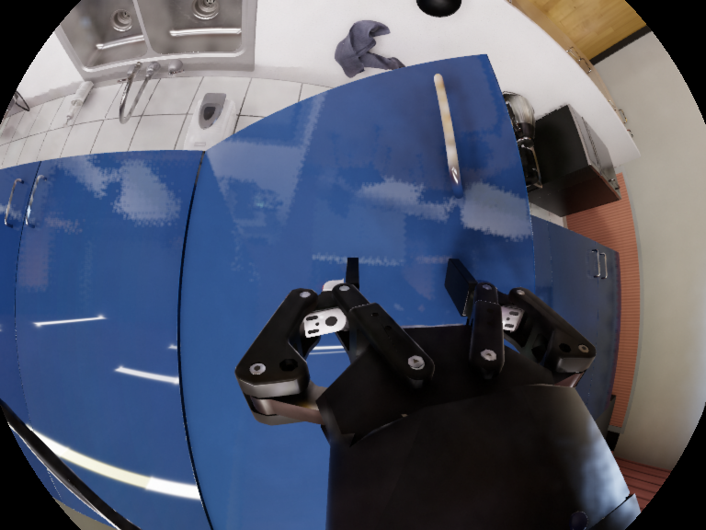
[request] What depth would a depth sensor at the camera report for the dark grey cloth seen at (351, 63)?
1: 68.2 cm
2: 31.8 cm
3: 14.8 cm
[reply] 1
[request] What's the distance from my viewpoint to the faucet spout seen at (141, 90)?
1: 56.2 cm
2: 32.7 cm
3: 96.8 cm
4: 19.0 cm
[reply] 1
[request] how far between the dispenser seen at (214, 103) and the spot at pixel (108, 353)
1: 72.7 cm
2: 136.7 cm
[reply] 1
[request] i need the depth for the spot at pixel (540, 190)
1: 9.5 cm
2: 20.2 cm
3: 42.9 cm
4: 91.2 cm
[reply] 4
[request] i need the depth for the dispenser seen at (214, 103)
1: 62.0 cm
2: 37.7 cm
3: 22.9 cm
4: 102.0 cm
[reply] 1
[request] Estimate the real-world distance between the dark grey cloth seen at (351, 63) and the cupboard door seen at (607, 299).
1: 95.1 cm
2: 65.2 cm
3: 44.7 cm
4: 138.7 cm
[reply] 4
